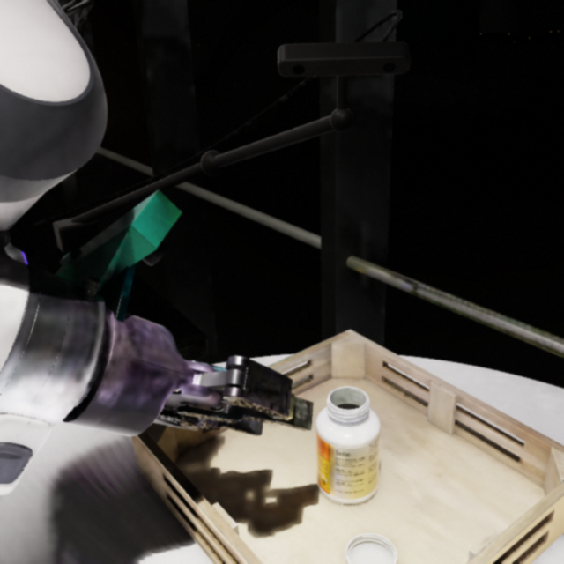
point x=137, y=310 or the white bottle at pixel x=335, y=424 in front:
white bottle at pixel x=335, y=424
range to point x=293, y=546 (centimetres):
50
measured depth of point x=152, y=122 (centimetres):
212
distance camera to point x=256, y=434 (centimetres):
49
